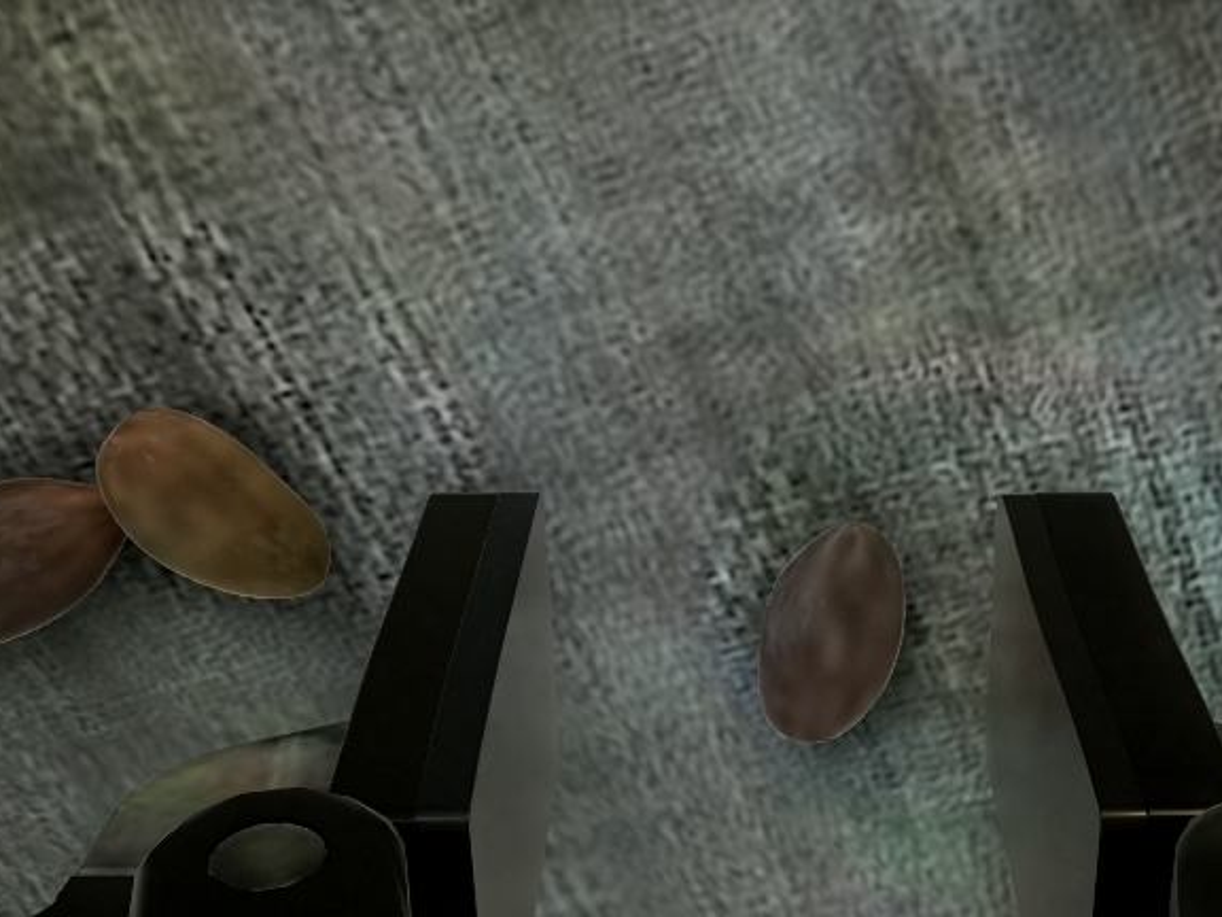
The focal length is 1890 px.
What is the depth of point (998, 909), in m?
0.160
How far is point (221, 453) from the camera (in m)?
0.131
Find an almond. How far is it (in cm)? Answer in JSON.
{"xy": [815, 608], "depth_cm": 13.7}
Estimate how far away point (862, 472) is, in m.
0.139
